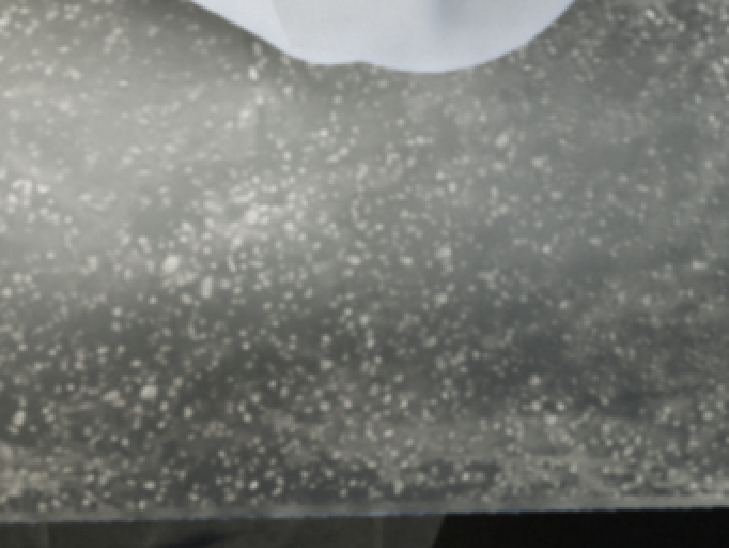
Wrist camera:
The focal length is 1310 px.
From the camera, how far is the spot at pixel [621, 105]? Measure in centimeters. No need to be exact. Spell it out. Thirty-one centimetres
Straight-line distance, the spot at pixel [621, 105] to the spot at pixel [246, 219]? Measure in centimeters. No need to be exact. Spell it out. Nine centimetres
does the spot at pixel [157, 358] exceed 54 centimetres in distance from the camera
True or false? False
